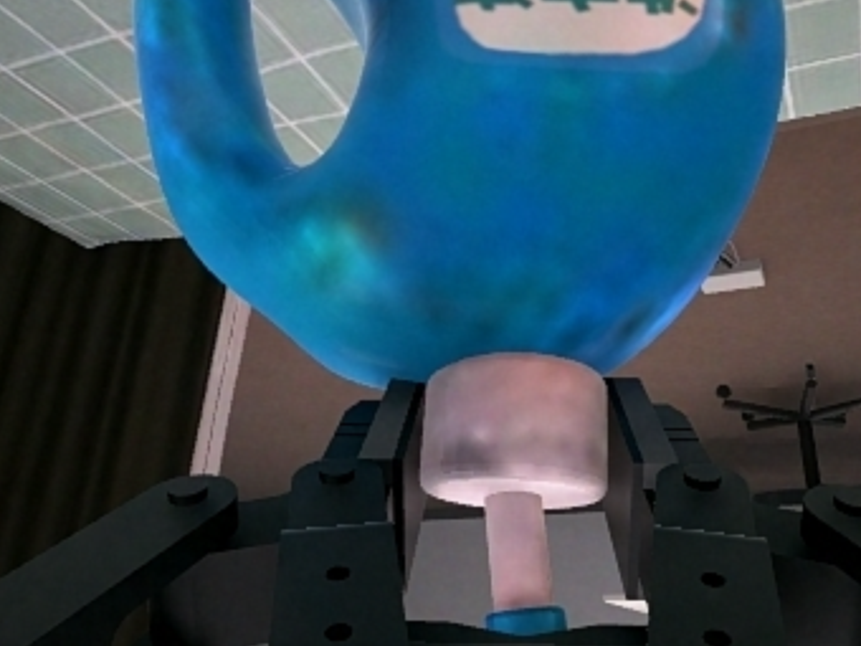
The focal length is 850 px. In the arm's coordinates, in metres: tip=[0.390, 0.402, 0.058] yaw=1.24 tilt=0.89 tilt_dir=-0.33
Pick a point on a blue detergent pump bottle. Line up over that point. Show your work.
Blue detergent pump bottle: pixel (624, 11)
Where the gripper would land: (515, 404)
Gap right in the image ≈ 0.017 m
Gap up in the image ≈ 0.042 m
Image right, in the arm's axes = (cos(yaw), sin(yaw)) = (cos(1.24), sin(1.24)) = (0.325, 0.946)
Image up, in the arm's axes = (-sin(yaw), cos(yaw)) = (-0.946, 0.325)
Move = gap right × image right + gap up × image up = 0.017 × (0.325, 0.946) + 0.042 × (-0.946, 0.325) = (-0.034, 0.030) m
Goal = tip + move = (0.390, 0.402) + (-0.034, 0.030) = (0.356, 0.432) m
Distance to move = √((-0.034)² + 0.030²) = 0.045 m
Already lined up (within 0.02 m)? 0.045 ≥ 0.02, so no
